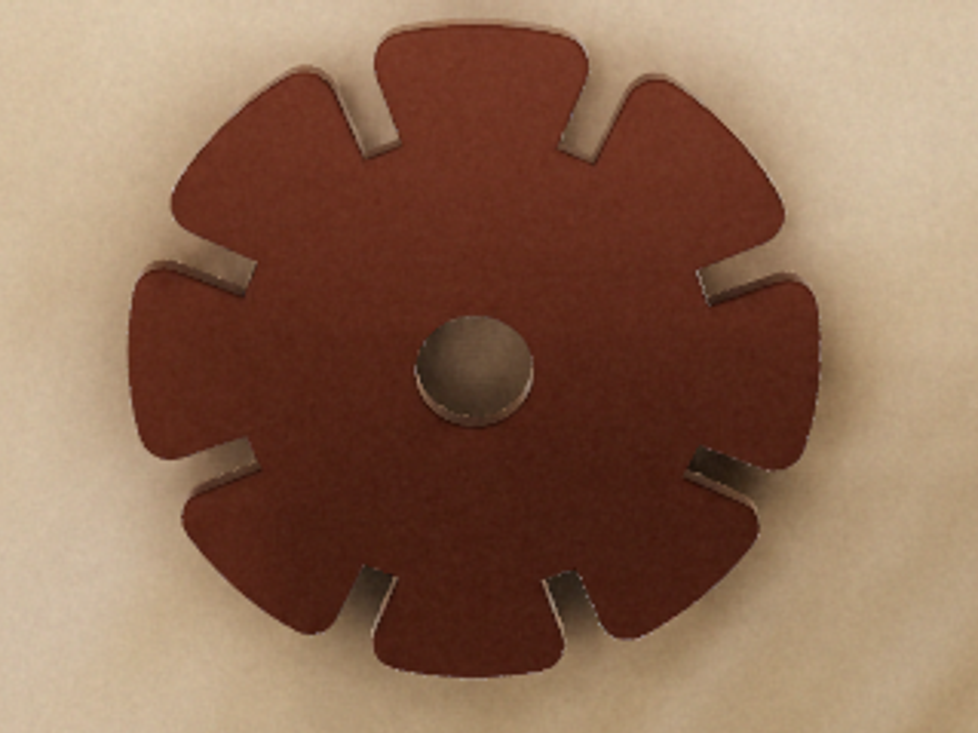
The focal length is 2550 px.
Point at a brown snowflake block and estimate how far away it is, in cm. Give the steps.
Pixel: (645, 329)
Edge pixels: (388, 573), (588, 66)
Span in the image = √((588 − 388)² + (573 − 66)²) = 545 px
Actual span ≈ 2.7 cm
Distance = focal length × actual span / span in the image = 2550 × 2.7 / 545 = 12.6 cm
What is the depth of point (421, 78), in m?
0.115
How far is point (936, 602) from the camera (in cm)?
13.1
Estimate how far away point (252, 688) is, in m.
0.133
